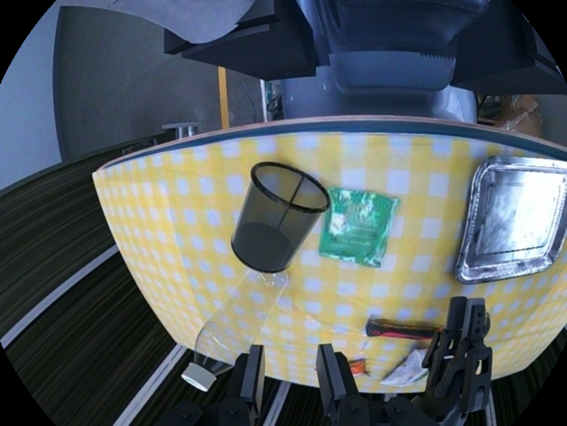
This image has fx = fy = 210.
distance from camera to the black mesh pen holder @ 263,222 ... 7.8 inches
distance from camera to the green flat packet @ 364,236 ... 10.1 inches
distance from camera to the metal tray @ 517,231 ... 6.8 inches
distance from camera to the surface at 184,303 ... 19.5 inches
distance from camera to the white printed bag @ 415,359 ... 11.9 inches
